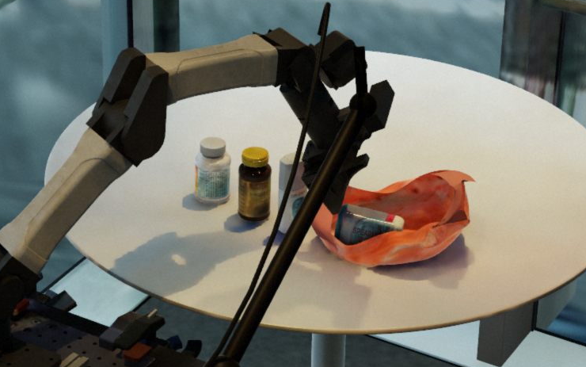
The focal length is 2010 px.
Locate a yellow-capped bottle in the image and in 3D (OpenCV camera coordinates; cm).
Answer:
[260, 181], at (-4.8, -0.4, 301.1)

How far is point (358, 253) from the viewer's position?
2.946m

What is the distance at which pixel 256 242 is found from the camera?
2994mm

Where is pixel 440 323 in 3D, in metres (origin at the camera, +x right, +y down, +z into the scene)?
(0.207, 0.195, 2.819)

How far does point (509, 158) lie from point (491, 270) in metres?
0.353

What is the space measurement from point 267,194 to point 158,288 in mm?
254

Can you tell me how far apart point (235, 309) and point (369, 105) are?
21.03 inches

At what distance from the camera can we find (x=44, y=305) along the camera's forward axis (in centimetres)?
291.1

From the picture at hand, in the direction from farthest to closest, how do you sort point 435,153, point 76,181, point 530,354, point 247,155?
point 530,354, point 435,153, point 247,155, point 76,181

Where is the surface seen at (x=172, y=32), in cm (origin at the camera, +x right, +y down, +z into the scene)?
(-27.3, -34.2, 455.3)

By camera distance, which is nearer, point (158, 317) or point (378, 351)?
point (158, 317)

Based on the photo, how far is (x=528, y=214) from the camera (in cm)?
309.1

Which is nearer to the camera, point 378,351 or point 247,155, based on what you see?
point 247,155

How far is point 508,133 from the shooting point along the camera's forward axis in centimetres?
332.3

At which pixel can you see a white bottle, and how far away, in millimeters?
[213, 168], 3056 millimeters

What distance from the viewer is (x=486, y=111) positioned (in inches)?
133.51

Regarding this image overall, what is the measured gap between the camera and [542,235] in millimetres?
3036

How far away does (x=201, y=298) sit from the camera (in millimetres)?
2856

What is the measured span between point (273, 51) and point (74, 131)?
653mm
